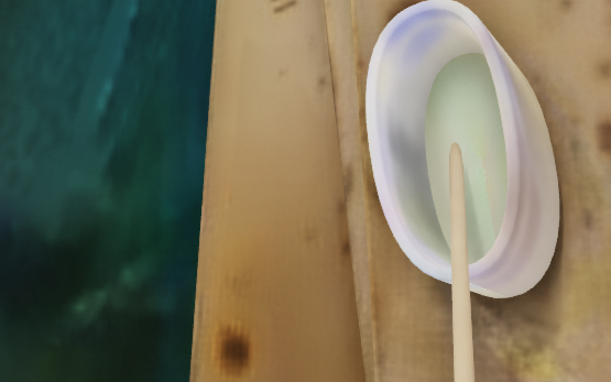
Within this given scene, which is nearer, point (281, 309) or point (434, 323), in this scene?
point (434, 323)

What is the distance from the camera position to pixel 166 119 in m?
0.215

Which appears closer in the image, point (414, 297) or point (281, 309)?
point (414, 297)

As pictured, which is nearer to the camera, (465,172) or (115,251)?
(465,172)

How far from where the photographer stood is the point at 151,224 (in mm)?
211

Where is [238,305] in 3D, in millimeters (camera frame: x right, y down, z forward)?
(-15, 25, 188)

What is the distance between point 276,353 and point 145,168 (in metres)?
0.063

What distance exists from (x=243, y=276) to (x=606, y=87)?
0.086 meters

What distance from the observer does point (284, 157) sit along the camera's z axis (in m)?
0.190

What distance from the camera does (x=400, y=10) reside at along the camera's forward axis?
0.168 meters

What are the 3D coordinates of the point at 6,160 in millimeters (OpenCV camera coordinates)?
(-86, -9, 241)

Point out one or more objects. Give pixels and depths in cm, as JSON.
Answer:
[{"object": "thin wooden stick", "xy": [462, 367], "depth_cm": 10.4}]

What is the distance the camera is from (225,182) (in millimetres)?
197

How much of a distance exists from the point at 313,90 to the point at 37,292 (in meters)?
0.094

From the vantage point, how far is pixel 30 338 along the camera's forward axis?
22.2 cm

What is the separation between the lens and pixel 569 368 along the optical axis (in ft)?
0.457

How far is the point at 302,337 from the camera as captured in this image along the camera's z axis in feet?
0.587

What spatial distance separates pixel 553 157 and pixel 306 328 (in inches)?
2.54
